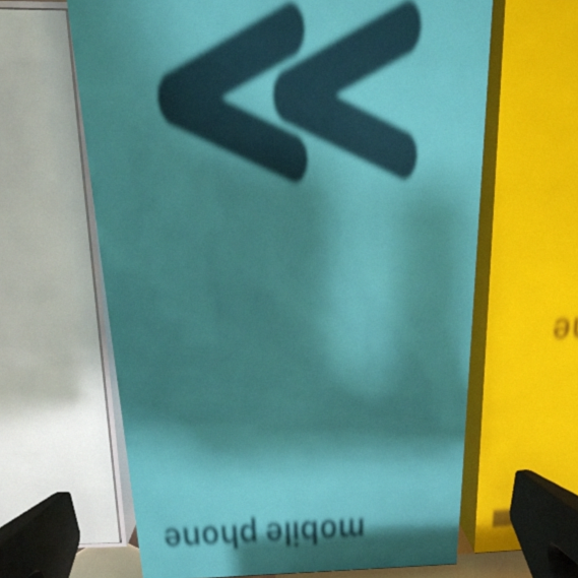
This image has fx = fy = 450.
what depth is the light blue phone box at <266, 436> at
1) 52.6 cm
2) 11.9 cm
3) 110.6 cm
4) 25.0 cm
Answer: 2
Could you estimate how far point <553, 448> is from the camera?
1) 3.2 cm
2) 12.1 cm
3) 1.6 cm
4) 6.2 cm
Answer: 2
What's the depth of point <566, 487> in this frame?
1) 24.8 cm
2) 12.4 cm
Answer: 2
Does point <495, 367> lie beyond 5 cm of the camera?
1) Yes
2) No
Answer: 1
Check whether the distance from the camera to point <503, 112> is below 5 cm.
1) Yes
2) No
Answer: 2
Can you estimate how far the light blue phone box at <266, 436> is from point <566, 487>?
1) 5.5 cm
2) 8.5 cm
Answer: 2
